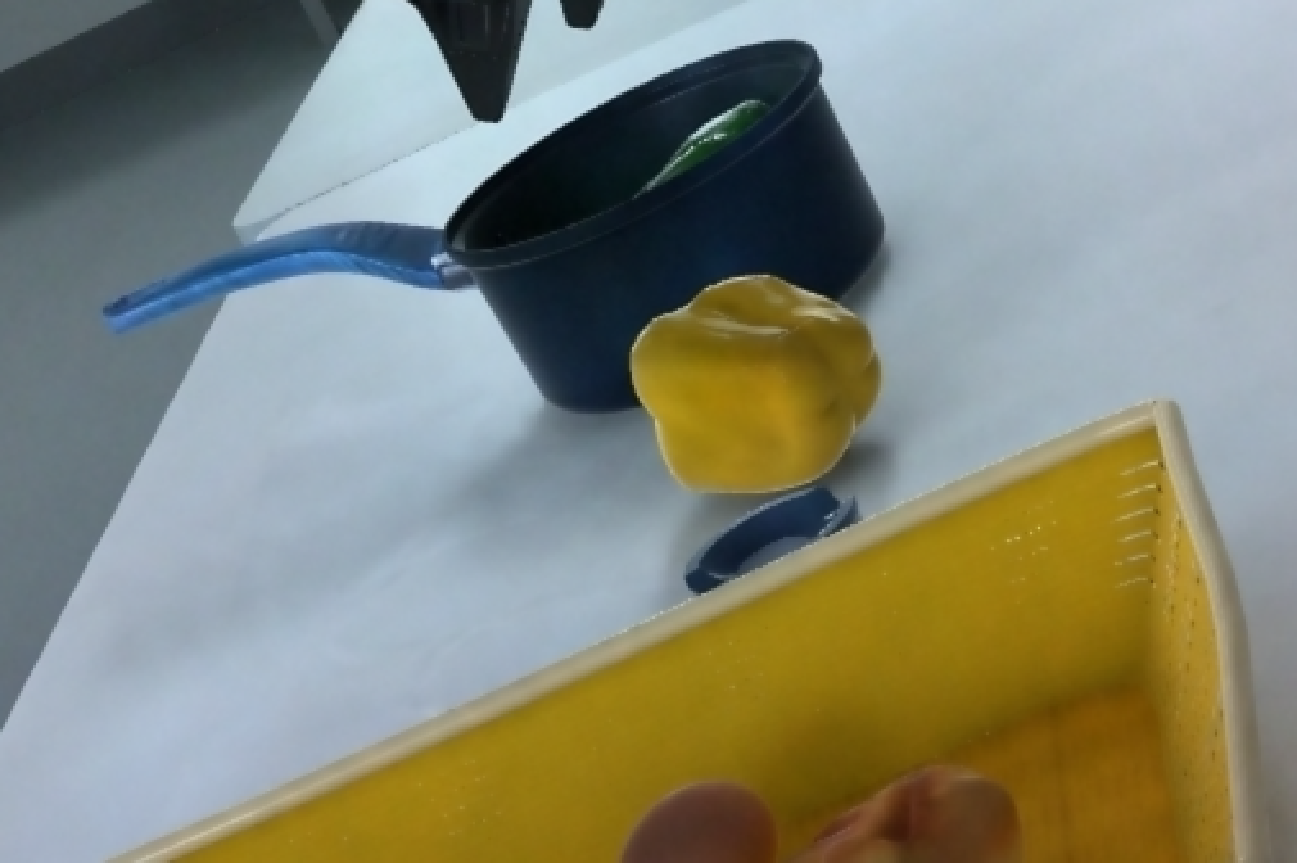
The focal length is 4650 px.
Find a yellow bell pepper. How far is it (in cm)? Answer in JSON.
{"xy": [753, 360], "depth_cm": 168.1}
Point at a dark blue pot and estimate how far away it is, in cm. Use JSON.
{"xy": [581, 319], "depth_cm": 186.1}
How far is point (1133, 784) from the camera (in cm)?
130.9
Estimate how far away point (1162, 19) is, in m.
2.025
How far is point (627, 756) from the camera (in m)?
1.423
